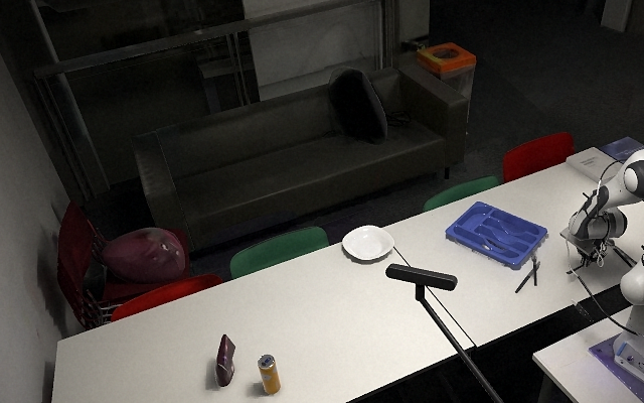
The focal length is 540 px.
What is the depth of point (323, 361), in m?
1.924
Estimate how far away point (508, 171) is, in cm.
286.8
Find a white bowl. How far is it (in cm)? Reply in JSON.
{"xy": [353, 243], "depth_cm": 239.5}
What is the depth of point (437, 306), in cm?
207.5
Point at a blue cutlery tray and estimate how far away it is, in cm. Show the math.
Pixel: (493, 229)
Endpoints: (457, 218), (532, 249)
Size in the image = √((532 − 457)² + (249 − 218)²) = 81 px
True size ≈ 34.3 cm
Depth = focal length × true size ÷ size in the image = 540 × 34.3 ÷ 81 = 228.7 cm
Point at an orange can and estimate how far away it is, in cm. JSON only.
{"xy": [270, 381], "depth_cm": 178.8}
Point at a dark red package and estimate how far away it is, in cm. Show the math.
Pixel: (221, 375)
Endpoints: (224, 386), (226, 334)
Size in the image = √((226 − 224)² + (386 − 334)²) = 52 px
True size ≈ 17.9 cm
Depth = focal length × true size ÷ size in the image = 540 × 17.9 ÷ 52 = 185.9 cm
